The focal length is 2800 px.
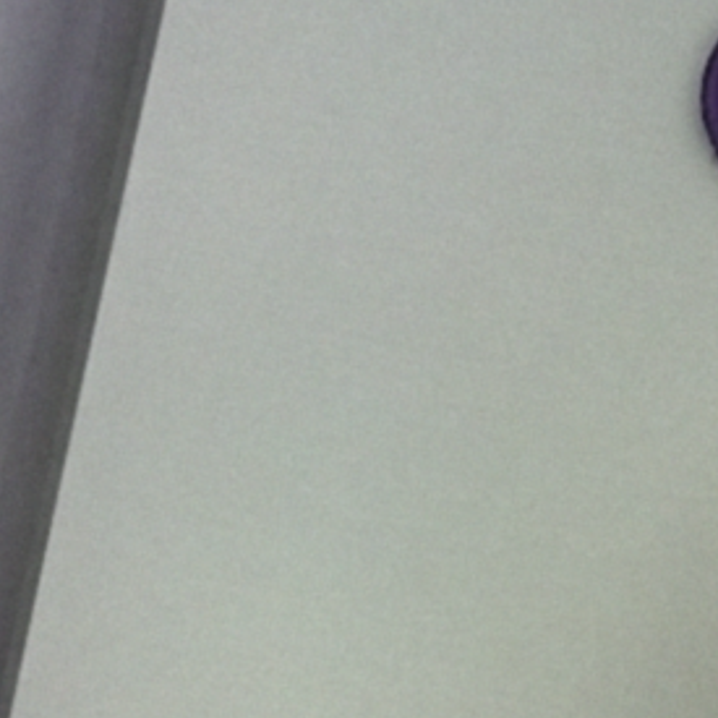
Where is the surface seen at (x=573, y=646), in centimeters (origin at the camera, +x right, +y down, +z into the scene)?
(6.9, 9.2, 90.0)

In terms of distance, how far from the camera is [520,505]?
911 millimetres

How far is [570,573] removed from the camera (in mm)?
904

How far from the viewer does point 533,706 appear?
0.90 m

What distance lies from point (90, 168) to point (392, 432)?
17.3cm

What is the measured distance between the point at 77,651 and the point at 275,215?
0.522 ft

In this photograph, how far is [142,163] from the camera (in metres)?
0.95

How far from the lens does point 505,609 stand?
906 mm

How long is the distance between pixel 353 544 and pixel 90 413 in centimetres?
10.1

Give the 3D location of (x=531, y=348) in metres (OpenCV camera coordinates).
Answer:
(0.056, -0.003, 0.918)

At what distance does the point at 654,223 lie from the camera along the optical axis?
0.92 metres

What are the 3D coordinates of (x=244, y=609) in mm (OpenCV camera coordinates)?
(-38, 82, 922)

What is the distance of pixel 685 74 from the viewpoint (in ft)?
3.03

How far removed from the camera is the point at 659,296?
2.996 feet

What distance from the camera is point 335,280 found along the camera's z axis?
0.93m

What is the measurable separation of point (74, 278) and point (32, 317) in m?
0.04
